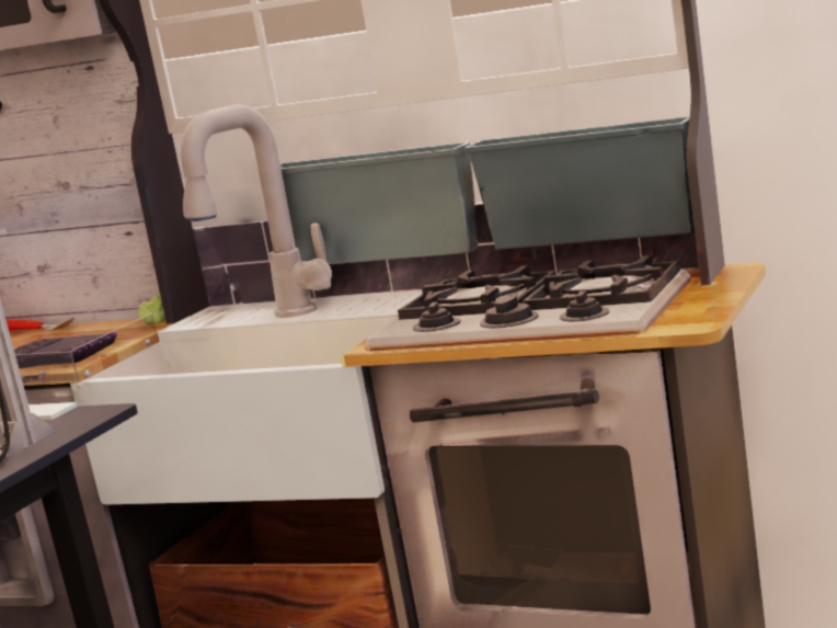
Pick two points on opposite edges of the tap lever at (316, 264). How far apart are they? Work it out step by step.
True span ≈ 7.8 cm
Edge pixels: (316, 223), (316, 290)
Span in pixels = 290 − 223 = 67 px
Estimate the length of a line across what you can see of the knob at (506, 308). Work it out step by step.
True span ≈ 4.5 cm
Edge pixels: (485, 313), (528, 305)
Span in pixels = √((528 − 485)² + (313 − 305)²) = 44 px
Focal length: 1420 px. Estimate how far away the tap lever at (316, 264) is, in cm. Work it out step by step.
Depth = focal length × true span ÷ span in pixels = 1420 × 7.8 ÷ 67 = 165.3 cm
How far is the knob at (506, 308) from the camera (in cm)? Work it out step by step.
Depth = focal length × true span ÷ span in pixels = 1420 × 4.5 ÷ 44 = 145.2 cm
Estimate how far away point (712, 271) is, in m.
1.511
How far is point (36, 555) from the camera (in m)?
1.640
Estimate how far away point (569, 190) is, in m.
1.551
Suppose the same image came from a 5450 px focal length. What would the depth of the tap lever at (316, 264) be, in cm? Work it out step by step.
Depth = focal length × true span ÷ span in pixels = 5450 × 7.8 ÷ 67 = 634.5 cm
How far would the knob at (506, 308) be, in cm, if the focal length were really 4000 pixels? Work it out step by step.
Depth = focal length × true span ÷ span in pixels = 4000 × 4.5 ÷ 44 = 409.1 cm
